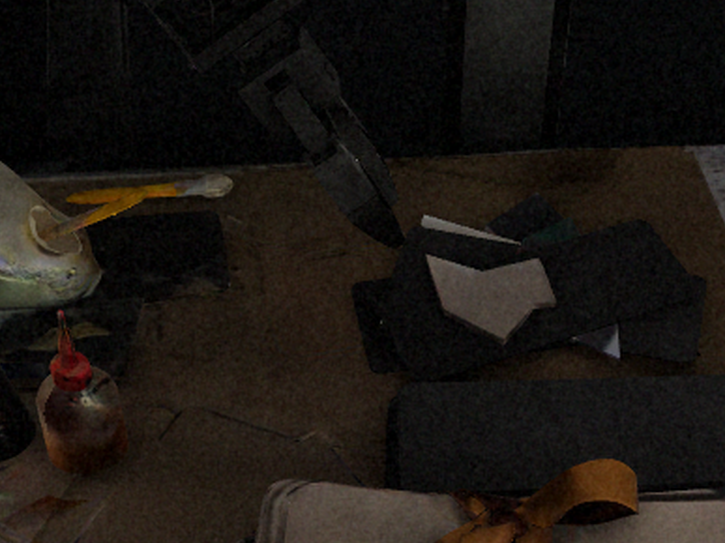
**Question:** How far off is the spot at (664,367) from whoever took this picture in feet? Answer in a sentence.
**Answer:** The range from the camera to the spot at (664,367) is 4.1 feet.

**Question:** For the spot at (459,158) and the spot at (679,336), which is farther from the camera? Answer in a sentence.
**Answer:** Between the spot at (459,158) and the spot at (679,336), the greater distance from the camera belongs to the spot at (459,158).

**Question:** Report the depth value at the spot at (536,358). I need it in feet. Answer in a sentence.
**Answer:** The z-distance from the camera to the spot at (536,358) is 4.1 feet.

**Question:** From where the camera is, is the spot at (53,32) the more distant one compared to the spot at (218,485)? Write 1 for yes and 0 for no.
**Answer:** 1

